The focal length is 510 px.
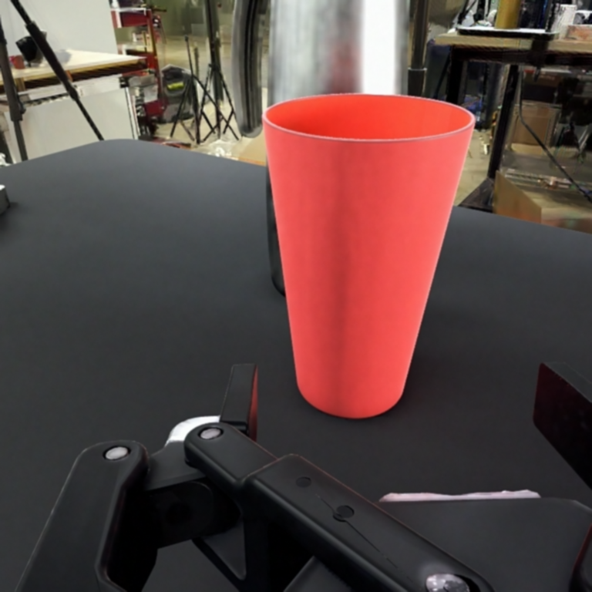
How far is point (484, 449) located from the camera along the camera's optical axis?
9.84 inches

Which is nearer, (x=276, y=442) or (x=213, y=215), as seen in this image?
(x=276, y=442)

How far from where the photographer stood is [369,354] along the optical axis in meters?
0.239

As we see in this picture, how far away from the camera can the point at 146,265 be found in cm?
41.6

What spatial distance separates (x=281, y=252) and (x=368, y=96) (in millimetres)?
89

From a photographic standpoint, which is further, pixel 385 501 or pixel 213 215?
pixel 213 215

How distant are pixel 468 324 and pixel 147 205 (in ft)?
1.134

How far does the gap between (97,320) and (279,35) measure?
21.5 centimetres

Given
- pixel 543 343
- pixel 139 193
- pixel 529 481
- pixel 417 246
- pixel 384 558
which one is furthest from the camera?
pixel 139 193

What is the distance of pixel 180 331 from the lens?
33.7cm

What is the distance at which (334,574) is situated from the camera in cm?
7.7

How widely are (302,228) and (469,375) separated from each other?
0.492 feet

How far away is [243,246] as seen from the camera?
0.444 meters

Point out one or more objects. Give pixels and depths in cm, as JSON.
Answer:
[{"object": "red cup", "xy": [357, 232], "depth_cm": 20.0}]

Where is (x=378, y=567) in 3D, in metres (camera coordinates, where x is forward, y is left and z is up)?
(0.070, -0.011, -0.037)

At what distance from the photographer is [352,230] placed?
20.0cm

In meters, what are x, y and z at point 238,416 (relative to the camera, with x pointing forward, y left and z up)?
(0.123, 0.014, -0.029)

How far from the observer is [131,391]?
0.943 ft
